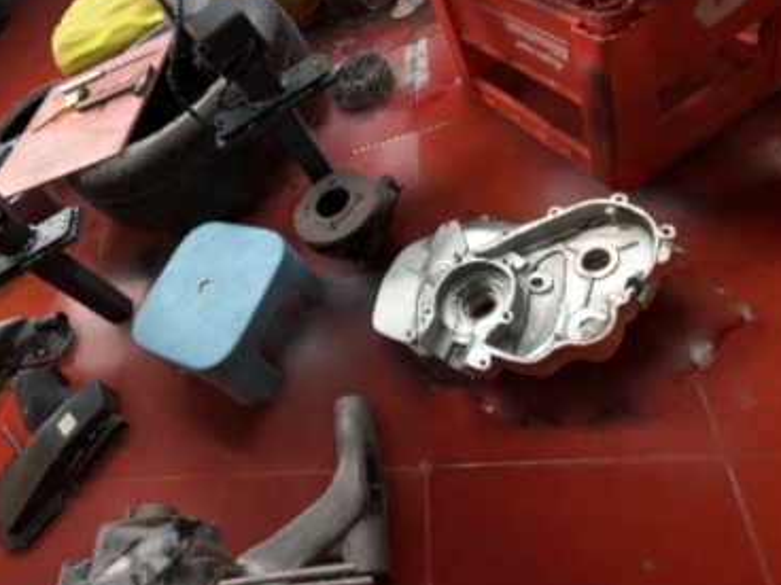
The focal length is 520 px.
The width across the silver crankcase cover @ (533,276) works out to 19 cm.
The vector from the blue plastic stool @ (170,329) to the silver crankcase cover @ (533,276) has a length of 52 cm.
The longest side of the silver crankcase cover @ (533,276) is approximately 36 cm.
